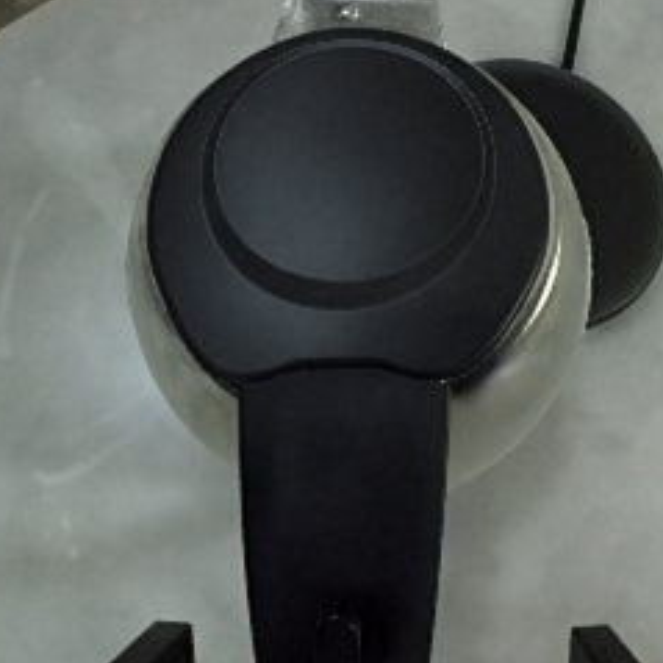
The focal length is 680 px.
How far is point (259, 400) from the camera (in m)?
0.123
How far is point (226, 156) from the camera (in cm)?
12.4
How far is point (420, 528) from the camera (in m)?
0.125
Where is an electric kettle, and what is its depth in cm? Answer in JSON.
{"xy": [328, 201], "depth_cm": 12.4}
